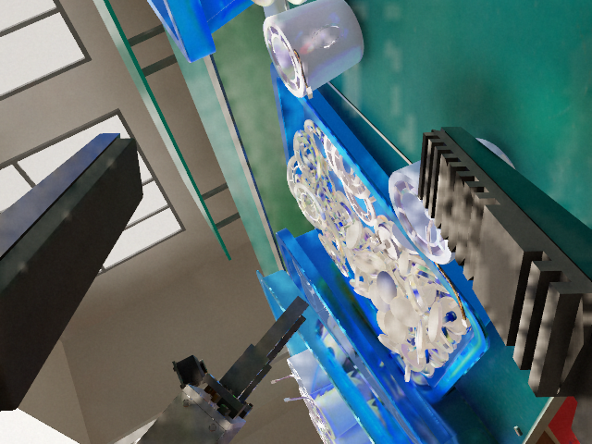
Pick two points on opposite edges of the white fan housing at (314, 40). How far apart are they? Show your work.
True size ≈ 5.4 cm
Edge pixels: (302, 5), (329, 81)
Size in pixels = √((329 − 302)² + (81 − 5)²) = 81 px
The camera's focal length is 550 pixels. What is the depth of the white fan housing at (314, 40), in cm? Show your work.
Depth = focal length × true size ÷ size in pixels = 550 × 5.4 ÷ 81 = 36.7 cm
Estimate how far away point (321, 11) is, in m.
0.371
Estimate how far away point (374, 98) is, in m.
0.416
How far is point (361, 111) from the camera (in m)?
0.451
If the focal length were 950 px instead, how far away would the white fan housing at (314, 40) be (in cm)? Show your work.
Depth = focal length × true size ÷ size in pixels = 950 × 5.4 ÷ 81 = 63.3 cm
